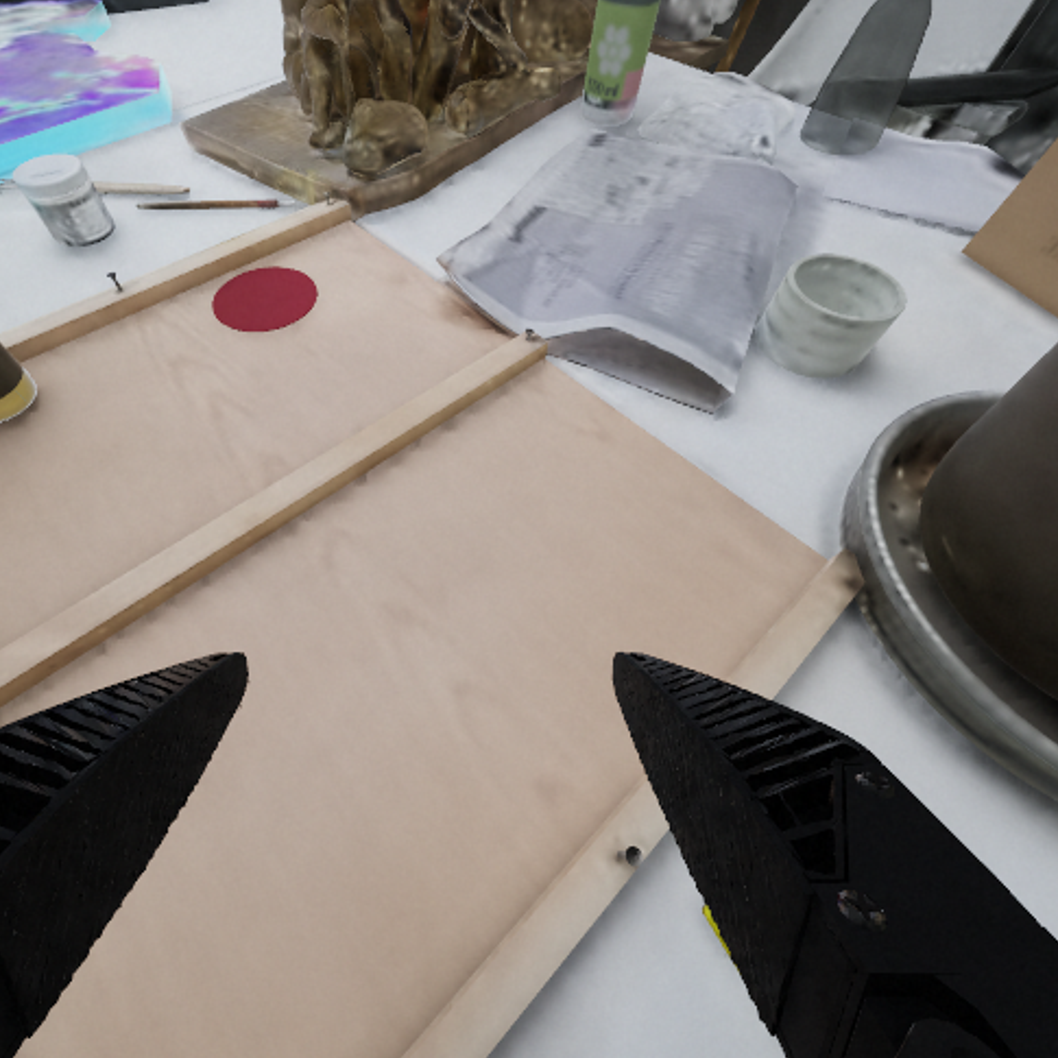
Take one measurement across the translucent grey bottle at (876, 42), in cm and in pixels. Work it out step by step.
True size ≈ 6.7 cm
Edges: (854, 32), (913, 61)
Size in pixels = √((913 − 854)² + (61 − 32)²) = 66 px
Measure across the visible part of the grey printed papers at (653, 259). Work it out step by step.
True size ≈ 26.3 cm
Edges: (500, 209), (763, 296)
Size in pixels = √((763 − 500)² + (296 − 209)²) = 277 px
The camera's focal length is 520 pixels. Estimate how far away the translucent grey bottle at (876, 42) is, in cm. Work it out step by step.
Distance = focal length × true size / size in pixels = 520 × 6.7 / 66 = 52.8 cm
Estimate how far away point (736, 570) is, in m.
0.32
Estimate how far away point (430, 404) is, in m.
0.37
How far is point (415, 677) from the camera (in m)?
0.29
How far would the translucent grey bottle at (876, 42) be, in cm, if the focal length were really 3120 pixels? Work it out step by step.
Distance = focal length × true size / size in pixels = 3120 × 6.7 / 66 = 316.7 cm
